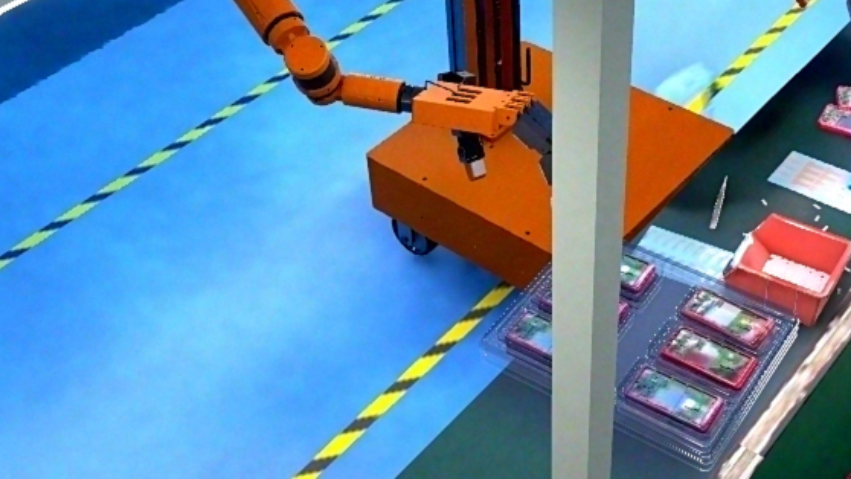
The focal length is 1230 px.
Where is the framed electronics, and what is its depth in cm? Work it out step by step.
Location: (668, 400)
Edges: (632, 379), (716, 417)
Apparent span = sqrt((716 - 632)^2 + (417 - 379)^2) = 92 px
Actual span ≈ 12.4 cm
Distance from the camera = focal length * actual span / apparent span = 1230 * 12.4 / 92 = 165.8 cm
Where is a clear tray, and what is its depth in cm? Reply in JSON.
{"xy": [647, 315], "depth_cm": 177.2}
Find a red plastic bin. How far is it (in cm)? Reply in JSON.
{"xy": [796, 246], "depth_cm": 187.5}
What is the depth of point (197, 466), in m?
2.508
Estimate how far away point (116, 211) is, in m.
3.129
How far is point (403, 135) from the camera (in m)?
2.810
